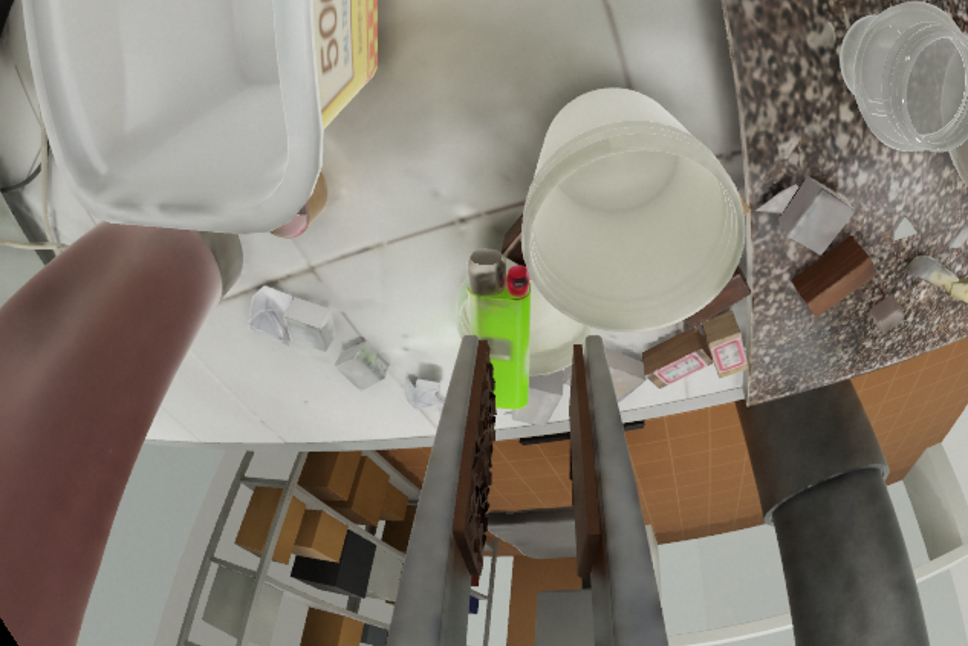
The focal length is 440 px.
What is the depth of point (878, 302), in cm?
16.8
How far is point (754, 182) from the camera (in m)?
0.138
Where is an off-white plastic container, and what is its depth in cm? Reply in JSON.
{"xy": [664, 244], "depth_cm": 13.8}
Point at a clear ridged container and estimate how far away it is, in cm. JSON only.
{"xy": [924, 88], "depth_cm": 9.5}
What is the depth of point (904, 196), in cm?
13.3
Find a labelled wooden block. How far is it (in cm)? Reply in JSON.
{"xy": [731, 343], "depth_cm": 18.5}
